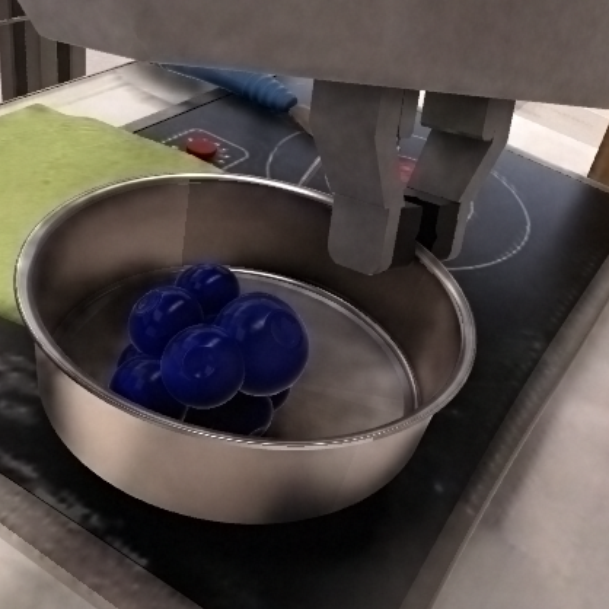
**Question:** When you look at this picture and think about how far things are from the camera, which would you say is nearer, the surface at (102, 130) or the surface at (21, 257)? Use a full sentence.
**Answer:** Looking at the surface at (102, 130) and the surface at (21, 257), the camera sits closer to the surface at (21, 257).

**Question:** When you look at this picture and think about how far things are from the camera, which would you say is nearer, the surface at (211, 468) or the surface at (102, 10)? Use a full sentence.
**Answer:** Looking at the surface at (211, 468) and the surface at (102, 10), the camera sits closer to the surface at (102, 10).

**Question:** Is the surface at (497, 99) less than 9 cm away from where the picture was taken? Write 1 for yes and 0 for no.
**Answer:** 0

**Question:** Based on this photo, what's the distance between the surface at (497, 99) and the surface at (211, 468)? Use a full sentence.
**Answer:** distance from the surface at (497, 99) to the surface at (211, 468) is roughly 12.1 cm

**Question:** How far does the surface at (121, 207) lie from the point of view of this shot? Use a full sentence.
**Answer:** The surface at (121, 207) lies at roughly 20.1 cm from the camera.

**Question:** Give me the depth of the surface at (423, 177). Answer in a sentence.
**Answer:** The camera's distance to the surface at (423, 177) comes out to 21.5 cm.

